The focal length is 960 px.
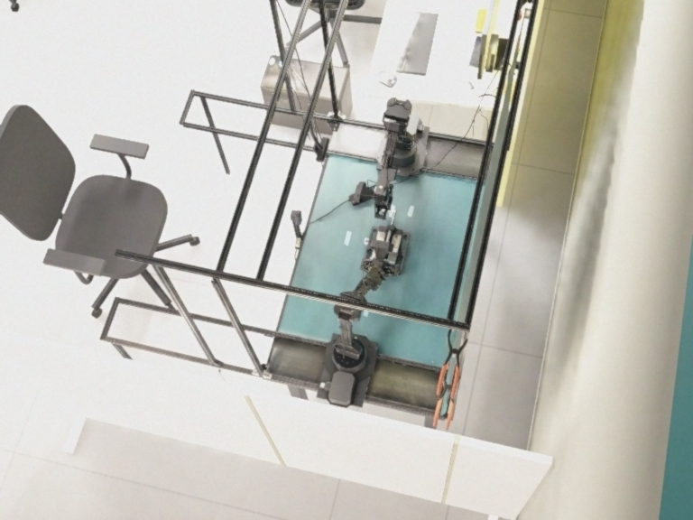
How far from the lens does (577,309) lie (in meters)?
3.44

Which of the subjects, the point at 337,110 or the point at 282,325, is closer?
the point at 282,325

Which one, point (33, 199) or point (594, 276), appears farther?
point (33, 199)

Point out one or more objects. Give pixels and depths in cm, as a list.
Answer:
- keyboard (420, 34): 441.0 cm
- monitor (488, 52): 418.8 cm

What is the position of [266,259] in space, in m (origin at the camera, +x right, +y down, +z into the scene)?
(-0.238, -0.001, 2.869)

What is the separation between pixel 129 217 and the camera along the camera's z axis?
4.39 metres

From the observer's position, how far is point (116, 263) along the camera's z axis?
4304 mm

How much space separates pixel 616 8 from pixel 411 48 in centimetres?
100.5

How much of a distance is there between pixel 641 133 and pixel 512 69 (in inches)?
25.37

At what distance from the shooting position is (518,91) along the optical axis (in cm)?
305.7

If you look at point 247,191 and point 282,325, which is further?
point 282,325

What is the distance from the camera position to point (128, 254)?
290.7 cm

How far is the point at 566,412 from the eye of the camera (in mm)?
3131

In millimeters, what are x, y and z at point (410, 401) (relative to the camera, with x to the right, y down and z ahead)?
(246, 546, 3722)

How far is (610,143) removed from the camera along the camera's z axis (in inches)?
137.64

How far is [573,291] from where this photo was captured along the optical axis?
3.76 meters

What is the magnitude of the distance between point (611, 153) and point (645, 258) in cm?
131.0

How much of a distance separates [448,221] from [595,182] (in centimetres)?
61.3
